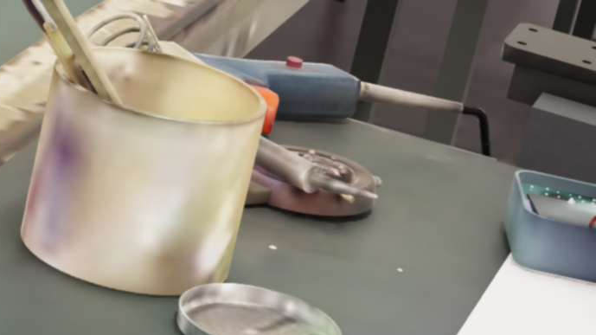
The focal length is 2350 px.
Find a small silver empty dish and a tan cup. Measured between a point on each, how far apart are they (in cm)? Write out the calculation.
Small silver empty dish: at (222, 325), depth ~ 93.7 cm
Tan cup: at (131, 225), depth ~ 94.0 cm
Difference in the image plane ~ 5.4 cm
Depth difference = 94.0 - 93.7 = 0.3 cm
Straight-line distance = sqrt(difference in the image plane**2 + depth difference**2) = sqrt(5.4**2 + 0.3**2) = 5.4 cm
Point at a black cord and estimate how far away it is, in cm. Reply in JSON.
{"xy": [482, 117], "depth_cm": 129.2}
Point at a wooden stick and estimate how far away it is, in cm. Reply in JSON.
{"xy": [66, 26], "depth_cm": 89.2}
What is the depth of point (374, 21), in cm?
251.0
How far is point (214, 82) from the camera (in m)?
1.003
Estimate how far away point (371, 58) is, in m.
2.522
